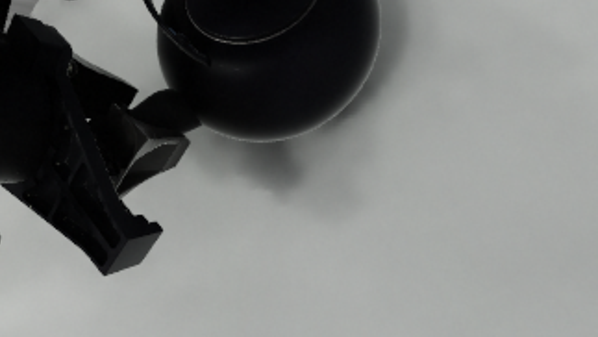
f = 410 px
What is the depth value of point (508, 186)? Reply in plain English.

Roughly 26.9cm.

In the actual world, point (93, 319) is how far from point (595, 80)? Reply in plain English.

About 33.2cm.

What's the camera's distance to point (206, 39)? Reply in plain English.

About 21.1cm from the camera.

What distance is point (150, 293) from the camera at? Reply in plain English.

About 25.3cm.

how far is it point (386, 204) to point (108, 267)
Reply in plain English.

It's about 17.5cm.

